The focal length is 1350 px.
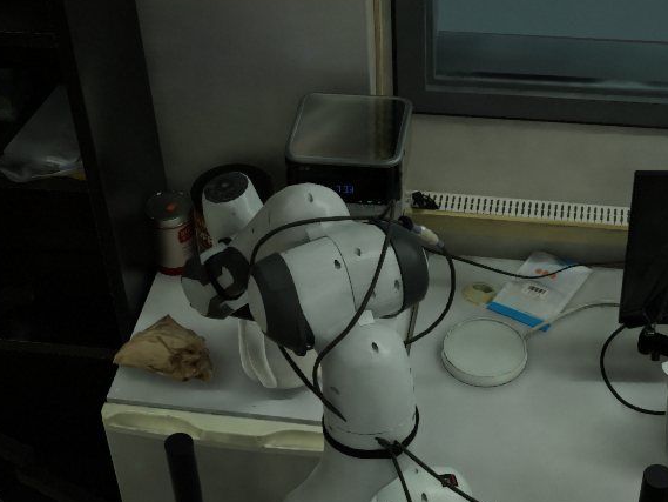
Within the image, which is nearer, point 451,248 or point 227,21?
point 227,21

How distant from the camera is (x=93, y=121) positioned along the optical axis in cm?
225.7

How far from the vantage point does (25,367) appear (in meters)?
3.167

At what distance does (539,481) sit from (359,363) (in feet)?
3.106

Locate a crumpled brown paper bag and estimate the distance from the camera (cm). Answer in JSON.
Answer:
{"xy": [180, 362], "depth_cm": 237.5}

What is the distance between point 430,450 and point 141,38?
91.9 centimetres

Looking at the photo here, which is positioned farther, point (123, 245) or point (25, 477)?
point (123, 245)

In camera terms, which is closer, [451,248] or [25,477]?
[25,477]

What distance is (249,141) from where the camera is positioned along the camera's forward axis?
8.595 feet

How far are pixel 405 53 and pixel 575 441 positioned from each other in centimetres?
77.6

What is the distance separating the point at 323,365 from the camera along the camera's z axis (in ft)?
5.156

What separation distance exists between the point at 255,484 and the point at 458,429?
1.262ft

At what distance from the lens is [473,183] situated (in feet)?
8.951

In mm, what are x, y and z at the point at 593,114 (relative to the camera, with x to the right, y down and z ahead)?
(486, -255, 2544)

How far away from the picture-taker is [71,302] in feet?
9.086

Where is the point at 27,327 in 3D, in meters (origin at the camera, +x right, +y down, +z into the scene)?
(-0.620, 0.154, 2.721)

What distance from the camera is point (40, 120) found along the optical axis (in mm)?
2433

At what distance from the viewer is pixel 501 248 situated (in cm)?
283.0
